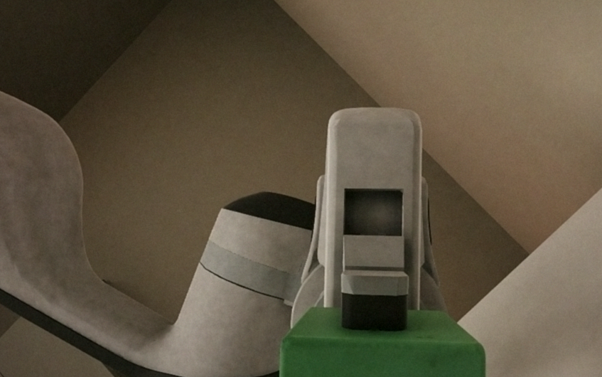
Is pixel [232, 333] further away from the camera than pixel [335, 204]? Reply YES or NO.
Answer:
YES
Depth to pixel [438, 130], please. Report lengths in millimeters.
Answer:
Seen from the camera, pixel [438, 130] lies at a depth of 1712 mm.
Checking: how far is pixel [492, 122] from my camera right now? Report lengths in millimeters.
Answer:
The distance between the lens and pixel [492, 122] is 1162 mm.
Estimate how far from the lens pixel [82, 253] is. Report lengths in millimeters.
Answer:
Pixel [82, 253] lies at roughly 358 mm from the camera.
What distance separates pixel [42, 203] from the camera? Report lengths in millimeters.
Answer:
The camera depth at pixel [42, 203] is 322 mm.
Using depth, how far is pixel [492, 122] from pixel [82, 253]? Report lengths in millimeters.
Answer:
The distance from pixel [492, 122] to pixel [82, 253] is 1134 mm.
